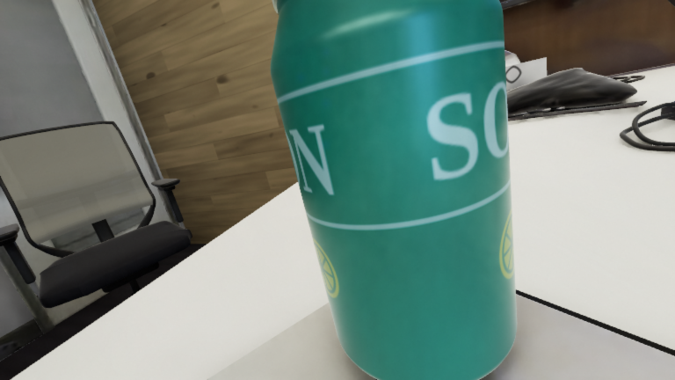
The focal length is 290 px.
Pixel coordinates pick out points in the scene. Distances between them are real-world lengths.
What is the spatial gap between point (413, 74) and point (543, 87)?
73.9cm

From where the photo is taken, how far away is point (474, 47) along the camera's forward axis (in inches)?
2.37

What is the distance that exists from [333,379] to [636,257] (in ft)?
0.553

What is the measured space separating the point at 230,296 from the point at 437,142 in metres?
0.186

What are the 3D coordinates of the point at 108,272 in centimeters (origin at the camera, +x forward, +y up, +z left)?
(99.3, -28.2, 78.6)

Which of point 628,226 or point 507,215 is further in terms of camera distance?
point 628,226

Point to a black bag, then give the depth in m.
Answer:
[546,96], 0.590 m

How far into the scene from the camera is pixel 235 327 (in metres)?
0.167

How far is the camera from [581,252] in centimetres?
16.4

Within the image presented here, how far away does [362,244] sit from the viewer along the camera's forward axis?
0.073 m

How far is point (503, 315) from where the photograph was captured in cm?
8.1

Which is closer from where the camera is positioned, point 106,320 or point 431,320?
point 431,320

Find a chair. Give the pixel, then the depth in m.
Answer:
(41, 214), 1.235 m

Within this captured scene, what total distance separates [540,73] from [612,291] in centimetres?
86.7

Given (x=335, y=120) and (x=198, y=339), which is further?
(x=198, y=339)

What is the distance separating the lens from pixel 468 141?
6.4 cm

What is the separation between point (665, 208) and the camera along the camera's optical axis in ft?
0.612

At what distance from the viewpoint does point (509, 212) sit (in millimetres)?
79

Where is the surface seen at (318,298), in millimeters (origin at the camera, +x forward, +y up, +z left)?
(176, -66, 12)
